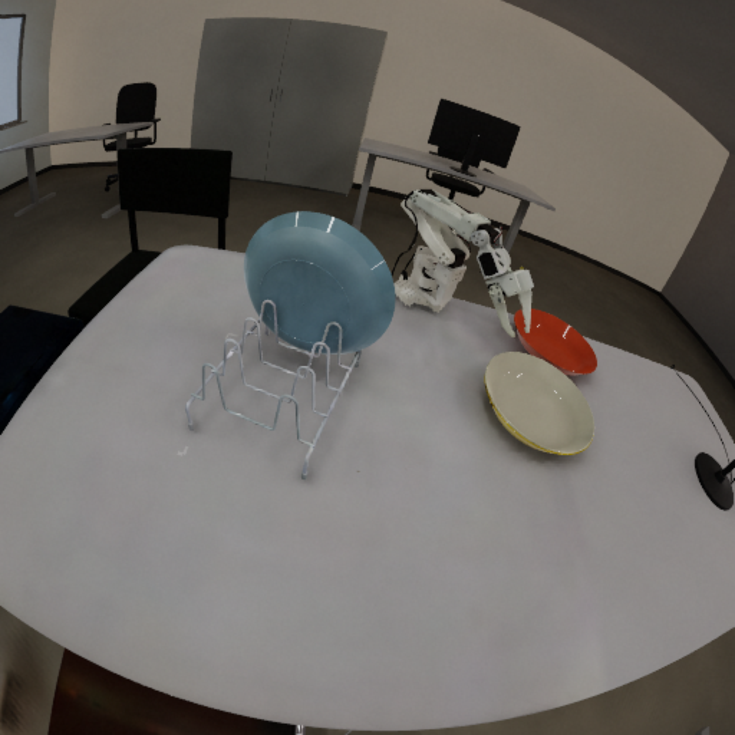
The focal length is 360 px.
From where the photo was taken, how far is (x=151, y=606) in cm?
22.7

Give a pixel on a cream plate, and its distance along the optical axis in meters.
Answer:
(567, 422), 0.510 meters

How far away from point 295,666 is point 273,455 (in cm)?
22.0

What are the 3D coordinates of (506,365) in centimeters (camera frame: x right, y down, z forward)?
(22.3, -0.3, 55.3)

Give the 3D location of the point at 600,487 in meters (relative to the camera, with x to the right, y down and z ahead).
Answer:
(0.343, 0.176, 0.434)

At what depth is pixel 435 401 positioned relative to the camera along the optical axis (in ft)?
1.62

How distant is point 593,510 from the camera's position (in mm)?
401

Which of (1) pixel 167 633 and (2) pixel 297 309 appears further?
(2) pixel 297 309

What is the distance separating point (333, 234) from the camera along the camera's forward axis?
13.86 inches

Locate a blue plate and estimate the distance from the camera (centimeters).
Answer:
(320, 267), 36.1 centimeters

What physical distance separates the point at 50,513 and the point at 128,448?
0.393 ft

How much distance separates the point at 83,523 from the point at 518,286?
634 millimetres

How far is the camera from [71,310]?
2.764 feet

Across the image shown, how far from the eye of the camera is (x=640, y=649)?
249 millimetres

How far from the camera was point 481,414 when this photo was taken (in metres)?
0.49

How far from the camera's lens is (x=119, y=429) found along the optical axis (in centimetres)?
34.4

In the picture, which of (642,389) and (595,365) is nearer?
(595,365)

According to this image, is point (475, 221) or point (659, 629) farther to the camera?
point (475, 221)

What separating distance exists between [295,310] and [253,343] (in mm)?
123
